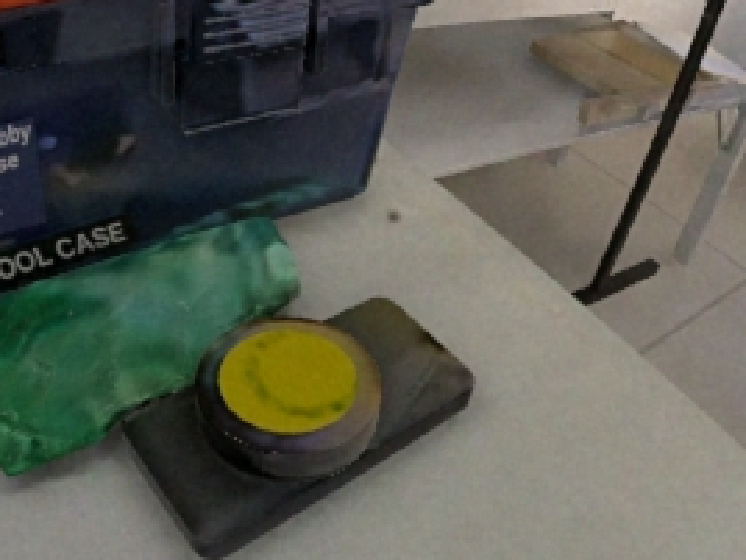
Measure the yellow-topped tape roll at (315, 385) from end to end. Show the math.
Real span ≈ 6.4 cm
Edge pixels: (194, 398), (381, 398)
Span in pixels = 381 − 194 = 187 px
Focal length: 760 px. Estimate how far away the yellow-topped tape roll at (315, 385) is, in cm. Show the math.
Depth = focal length × real span ÷ span in pixels = 760 × 6.4 ÷ 187 = 26.0 cm
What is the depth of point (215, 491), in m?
0.24
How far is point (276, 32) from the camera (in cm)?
28.3
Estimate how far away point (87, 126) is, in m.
0.27
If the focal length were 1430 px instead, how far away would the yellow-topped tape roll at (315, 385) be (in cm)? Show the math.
Depth = focal length × real span ÷ span in pixels = 1430 × 6.4 ÷ 187 = 48.9 cm
